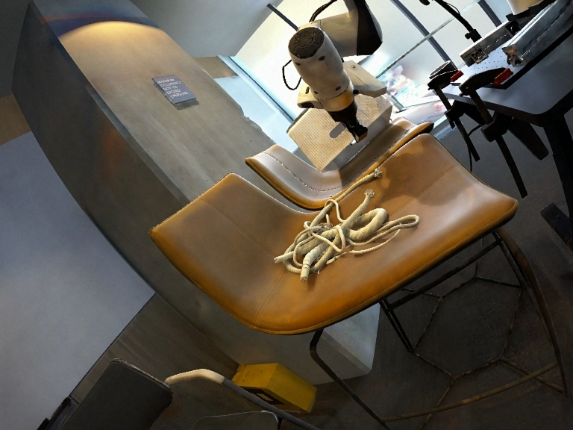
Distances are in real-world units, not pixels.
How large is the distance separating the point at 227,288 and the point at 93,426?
806mm

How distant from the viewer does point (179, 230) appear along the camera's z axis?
459 mm

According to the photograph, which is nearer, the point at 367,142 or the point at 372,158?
the point at 372,158

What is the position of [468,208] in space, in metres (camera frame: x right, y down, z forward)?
(0.212, -0.007, 0.257)

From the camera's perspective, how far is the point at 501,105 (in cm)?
26.9

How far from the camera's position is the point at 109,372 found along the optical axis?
2.248ft

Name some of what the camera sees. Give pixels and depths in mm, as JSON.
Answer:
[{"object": "white cord", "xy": [390, 230], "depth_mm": 370}, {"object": "dark grey armchair", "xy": [113, 400], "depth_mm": 621}, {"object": "braided white rope", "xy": [368, 195], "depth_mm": 533}, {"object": "thick white rope", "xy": [372, 215], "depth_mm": 504}, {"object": "brown chair", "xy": [207, 242], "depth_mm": 486}]

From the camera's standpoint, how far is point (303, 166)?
3.432ft

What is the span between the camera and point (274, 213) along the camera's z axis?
68.4cm

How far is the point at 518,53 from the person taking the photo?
0.813 feet

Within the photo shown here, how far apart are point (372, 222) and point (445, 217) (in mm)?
167

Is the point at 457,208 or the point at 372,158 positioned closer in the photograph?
the point at 457,208

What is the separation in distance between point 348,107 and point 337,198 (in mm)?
252

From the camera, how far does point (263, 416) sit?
580mm

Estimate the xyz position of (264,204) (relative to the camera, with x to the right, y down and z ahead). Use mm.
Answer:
(-57, -26, 681)

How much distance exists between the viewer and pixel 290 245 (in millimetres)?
606

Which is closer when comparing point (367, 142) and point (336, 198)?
point (336, 198)

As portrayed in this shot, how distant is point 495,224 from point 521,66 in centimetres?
31.1
